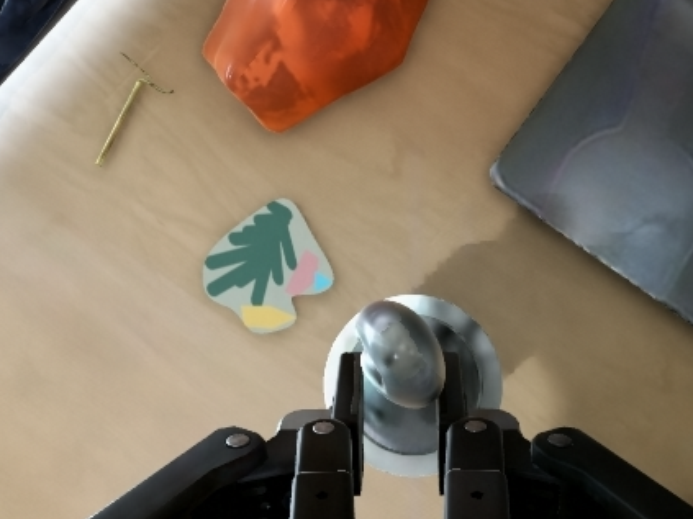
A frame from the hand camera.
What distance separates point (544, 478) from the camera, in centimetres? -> 16.7 centimetres
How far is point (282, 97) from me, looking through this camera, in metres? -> 0.439 metres
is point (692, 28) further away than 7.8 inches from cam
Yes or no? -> yes
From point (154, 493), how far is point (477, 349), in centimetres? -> 15.8 centimetres
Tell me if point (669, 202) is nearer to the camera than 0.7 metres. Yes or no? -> yes
